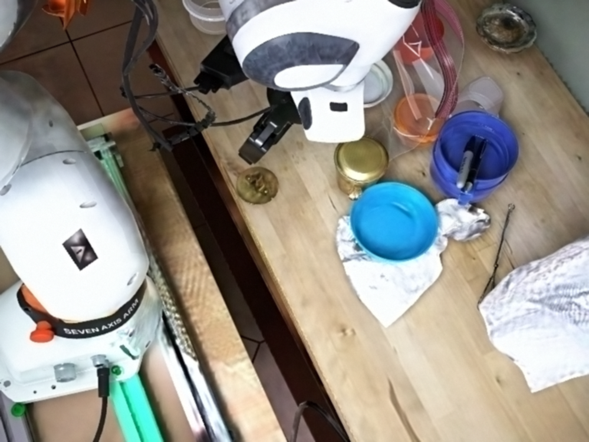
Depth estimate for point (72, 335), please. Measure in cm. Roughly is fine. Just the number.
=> 85
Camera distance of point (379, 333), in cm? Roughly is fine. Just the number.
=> 98
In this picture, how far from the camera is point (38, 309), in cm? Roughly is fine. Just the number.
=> 83
